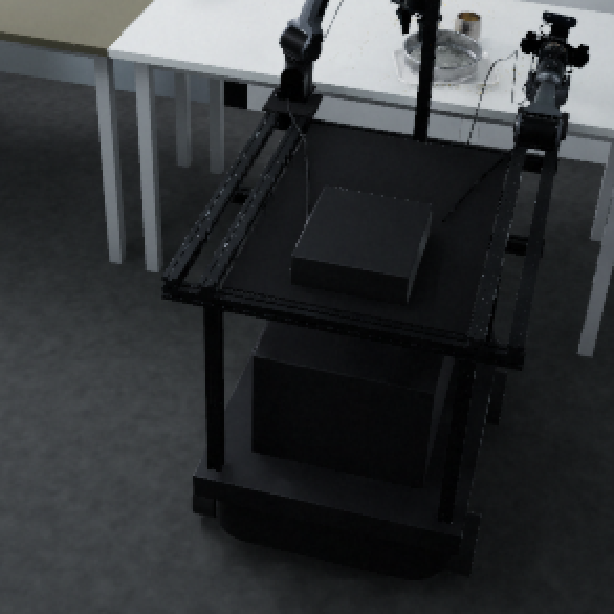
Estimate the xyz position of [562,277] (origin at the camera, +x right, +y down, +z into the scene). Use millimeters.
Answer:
(784, -91, 3486)

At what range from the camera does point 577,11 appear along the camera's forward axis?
127.63 inches

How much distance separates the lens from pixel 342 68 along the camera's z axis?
2910 mm

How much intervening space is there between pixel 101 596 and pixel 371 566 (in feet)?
1.93

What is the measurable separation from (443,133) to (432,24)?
5.371 feet

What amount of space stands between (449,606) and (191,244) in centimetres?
98.3

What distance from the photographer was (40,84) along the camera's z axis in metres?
4.33

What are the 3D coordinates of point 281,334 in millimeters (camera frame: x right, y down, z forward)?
(-52, 56, 2419)

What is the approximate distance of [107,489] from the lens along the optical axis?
2778mm

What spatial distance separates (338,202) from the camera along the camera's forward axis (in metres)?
2.33

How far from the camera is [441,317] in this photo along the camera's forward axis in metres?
2.16

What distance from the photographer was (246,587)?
2.57 m

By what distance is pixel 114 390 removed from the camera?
3040mm

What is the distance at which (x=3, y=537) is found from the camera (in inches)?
104.69

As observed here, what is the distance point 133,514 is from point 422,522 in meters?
0.72

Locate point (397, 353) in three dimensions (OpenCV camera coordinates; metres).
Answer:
(0.188, 0.094, 2.384)
